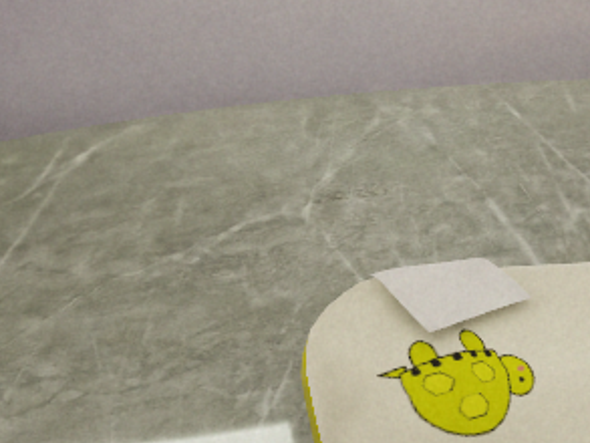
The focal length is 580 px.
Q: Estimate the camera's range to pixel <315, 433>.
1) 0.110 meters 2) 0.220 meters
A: 2) 0.220 meters
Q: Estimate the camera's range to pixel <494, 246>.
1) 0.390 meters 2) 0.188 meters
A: 1) 0.390 meters
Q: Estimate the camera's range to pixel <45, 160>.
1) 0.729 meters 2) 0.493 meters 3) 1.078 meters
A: 2) 0.493 meters
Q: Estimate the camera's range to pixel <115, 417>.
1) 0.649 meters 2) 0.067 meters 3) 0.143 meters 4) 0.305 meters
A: 4) 0.305 meters
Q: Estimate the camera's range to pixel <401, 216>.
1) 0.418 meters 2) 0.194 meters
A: 1) 0.418 meters
